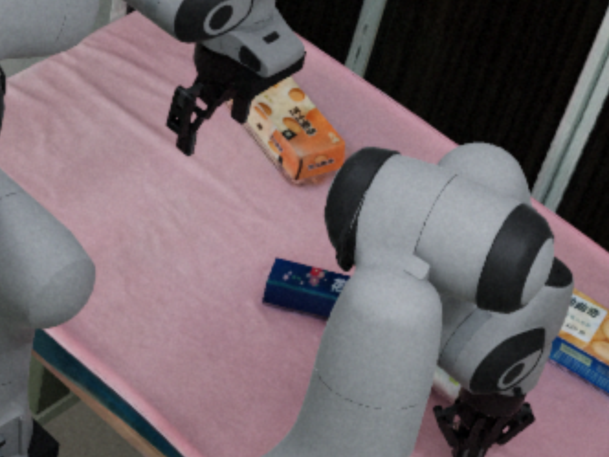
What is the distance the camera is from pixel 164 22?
199.4cm

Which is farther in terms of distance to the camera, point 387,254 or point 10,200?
point 10,200

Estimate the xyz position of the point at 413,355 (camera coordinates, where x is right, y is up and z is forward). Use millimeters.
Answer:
(97, -113, 1678)

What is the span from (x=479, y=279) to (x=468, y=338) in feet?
1.274

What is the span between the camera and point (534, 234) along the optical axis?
1.688m

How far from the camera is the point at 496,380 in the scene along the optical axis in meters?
2.077

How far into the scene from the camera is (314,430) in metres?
1.733

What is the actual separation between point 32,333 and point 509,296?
642 mm

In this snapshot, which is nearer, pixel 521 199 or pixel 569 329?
pixel 521 199

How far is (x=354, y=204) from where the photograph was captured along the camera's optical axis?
5.649 ft

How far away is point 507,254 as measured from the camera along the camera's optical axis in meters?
1.679

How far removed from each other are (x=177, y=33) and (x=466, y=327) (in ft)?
1.483

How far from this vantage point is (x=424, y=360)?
1690mm

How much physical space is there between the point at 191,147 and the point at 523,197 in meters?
0.531

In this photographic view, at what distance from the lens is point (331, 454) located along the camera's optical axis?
68.02 inches

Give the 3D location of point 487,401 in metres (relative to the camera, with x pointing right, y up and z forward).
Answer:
(0.215, -0.203, 2.224)

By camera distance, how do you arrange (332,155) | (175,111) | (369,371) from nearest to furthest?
(369,371) < (175,111) < (332,155)

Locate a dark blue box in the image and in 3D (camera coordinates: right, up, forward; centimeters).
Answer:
[285,274], at (-2.6, -6.1, 251.8)
